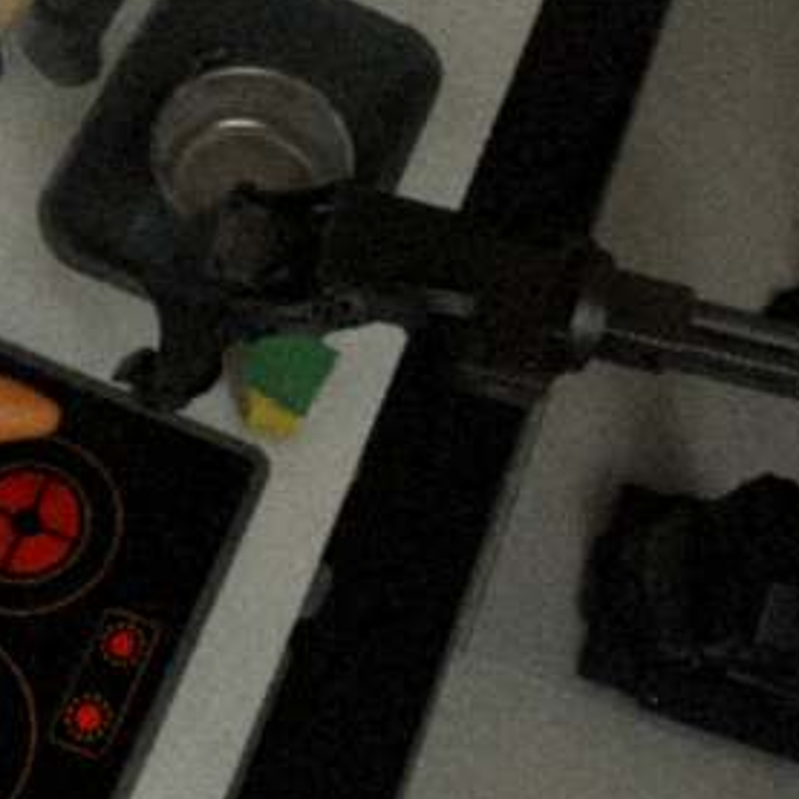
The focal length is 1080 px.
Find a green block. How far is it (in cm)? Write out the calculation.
Position in the image: (272, 359)
Opposite edges: (254, 346), (323, 386)
Span in pixels = sqrt((323 - 254)^2 + (386 - 346)^2) = 80 px
Actual span: about 3.8 cm
Distance from the camera = focal length * actual span / span in pixels = 1080 * 3.8 / 80 = 51.3 cm
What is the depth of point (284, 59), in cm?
72.1
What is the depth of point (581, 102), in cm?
139.5
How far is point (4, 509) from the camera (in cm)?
54.3
